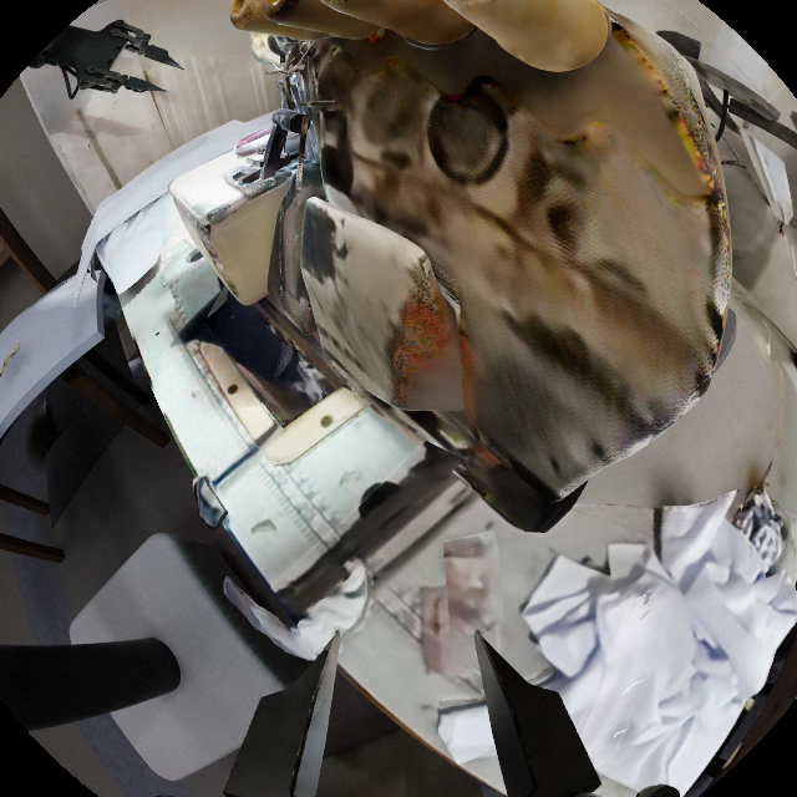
Prompt: Gripper aimed at the white cloth strip seen at column 344, row 597, within 2 centimeters? Reply YES or NO.
Response: NO

Prompt: How far off is the fabric panel seen at column 122, row 262 from the fingertips in each gripper direction? No need to be exact.
Response: left 29 centimeters, up 20 centimeters, forward 19 centimeters

Prompt: How far do the arm's fingertips sit from the pinkish rectangular sheet? No need to be exact.
Response: about 7 centimeters

Prompt: Is pixel column 741, row 527 at a distance of less than 40 centimeters from the tips of the gripper fingers? Reply YES or NO.
Response: YES

Prompt: Quick one: in the hand's frame, is pixel column 557, row 328 up or down from the tool line, and how far? No need to be exact.
Response: up 9 centimeters

Prompt: What is the lateral distance, with direction, from the gripper tips to pixel column 557, row 328? No need to be exact.
Response: right 4 centimeters

